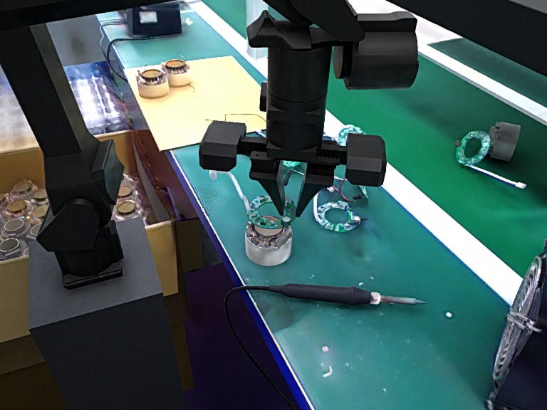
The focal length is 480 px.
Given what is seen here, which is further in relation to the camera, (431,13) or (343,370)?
(431,13)

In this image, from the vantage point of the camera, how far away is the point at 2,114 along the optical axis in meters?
1.20

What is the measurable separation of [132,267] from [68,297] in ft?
0.25

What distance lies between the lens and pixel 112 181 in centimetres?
48.8

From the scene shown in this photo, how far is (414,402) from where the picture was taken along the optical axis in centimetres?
44.1

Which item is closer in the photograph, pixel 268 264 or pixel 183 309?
pixel 268 264

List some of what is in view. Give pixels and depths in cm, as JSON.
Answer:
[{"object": "black soldering iron", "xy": [326, 295], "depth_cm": 51.8}, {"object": "green ring board", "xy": [280, 223], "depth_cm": 53.7}, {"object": "motor assembly", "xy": [505, 133], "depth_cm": 72.4}, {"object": "cream round housing", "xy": [155, 89], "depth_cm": 87.6}]

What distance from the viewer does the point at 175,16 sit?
44.22 inches

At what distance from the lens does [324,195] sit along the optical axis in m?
0.68

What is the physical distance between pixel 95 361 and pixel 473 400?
0.41m

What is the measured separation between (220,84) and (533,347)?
72.7 centimetres

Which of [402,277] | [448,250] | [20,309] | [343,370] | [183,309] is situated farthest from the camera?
[183,309]

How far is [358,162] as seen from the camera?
466 millimetres

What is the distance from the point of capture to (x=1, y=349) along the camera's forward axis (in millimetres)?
892

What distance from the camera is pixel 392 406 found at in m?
0.44

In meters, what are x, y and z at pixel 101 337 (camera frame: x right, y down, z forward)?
(-0.196, 0.151, 0.549)

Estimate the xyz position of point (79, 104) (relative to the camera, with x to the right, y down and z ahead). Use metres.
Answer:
(-0.503, -0.260, 1.249)

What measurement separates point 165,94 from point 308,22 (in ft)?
1.85
